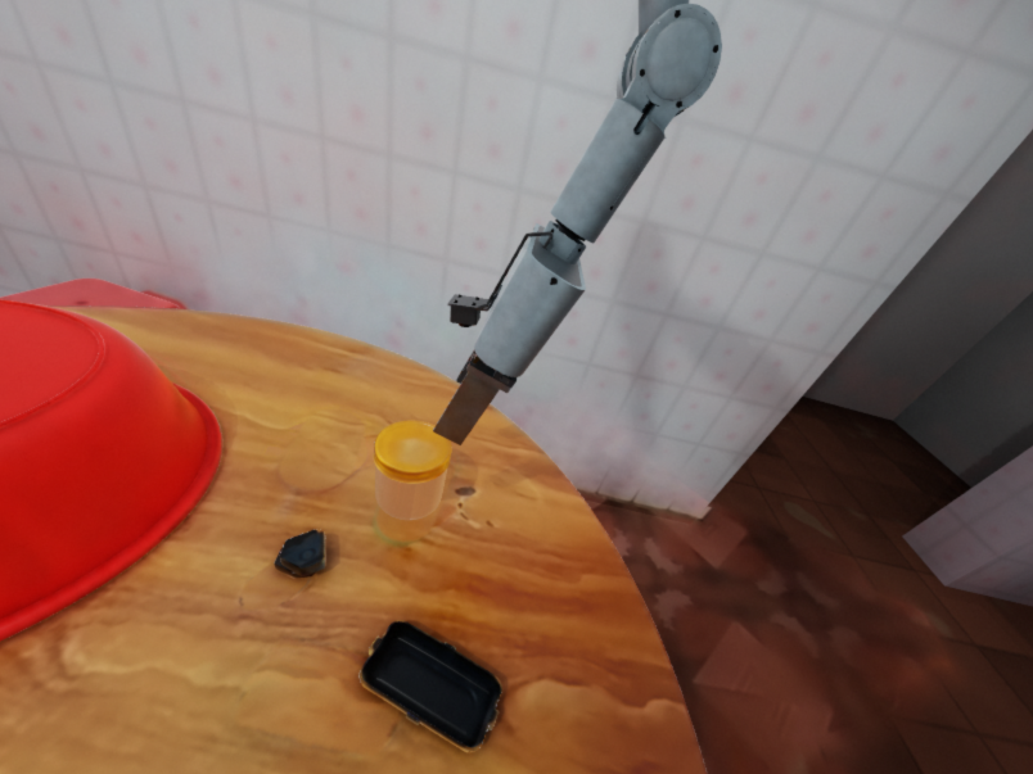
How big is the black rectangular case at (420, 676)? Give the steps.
Actual size ≈ 12.0 cm
Edges: (372, 644), (494, 725)
Size in the image = sqrt((494 - 372)^2 + (725 - 644)^2) = 146 px
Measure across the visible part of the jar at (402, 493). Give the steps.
Actual size ≈ 7.6 cm
Edges: (375, 493), (441, 494)
Size in the image = sqrt((441 - 375)^2 + (494 - 493)^2) = 66 px
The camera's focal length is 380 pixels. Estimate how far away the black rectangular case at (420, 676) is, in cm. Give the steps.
Depth = focal length * actual size / size in the image = 380 * 12.0 / 146 = 31.2 cm
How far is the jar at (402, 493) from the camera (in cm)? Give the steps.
Depth = focal length * actual size / size in the image = 380 * 7.6 / 66 = 43.8 cm
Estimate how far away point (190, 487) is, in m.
0.41
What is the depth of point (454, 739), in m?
0.30
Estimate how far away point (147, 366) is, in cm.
40.0
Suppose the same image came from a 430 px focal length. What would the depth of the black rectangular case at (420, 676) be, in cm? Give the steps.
Depth = focal length * actual size / size in the image = 430 * 12.0 / 146 = 35.3 cm
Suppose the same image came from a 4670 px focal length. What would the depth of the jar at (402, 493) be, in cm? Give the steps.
Depth = focal length * actual size / size in the image = 4670 * 7.6 / 66 = 537.8 cm
